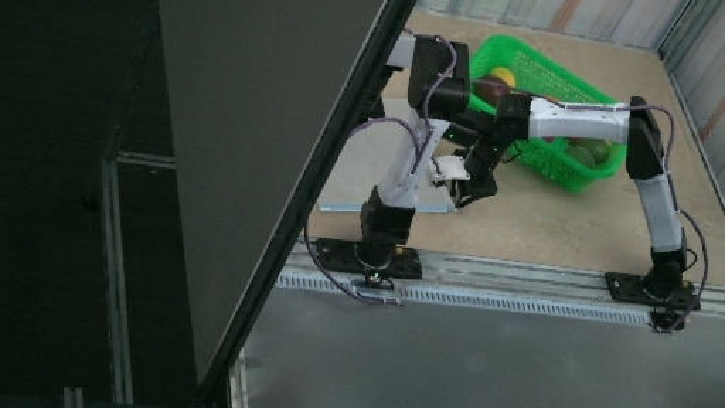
What's the z-distance of pixel (633,149) from the camera, in meters?

2.81

Depth reading at pixel (150,26), in meters?

3.39

Pixel (490,31) vs pixel (210,80): how much deeper into the scene is the first, in meters?

0.67

Find the real distance, not the image one, between pixel (591,199) and pixel (490,31). In meters, please.

0.49

How much more depth does pixel (19,48) have than pixel (397,65), in meters?

1.25

What's the camera depth reading for pixel (591,199), in meters?

3.24

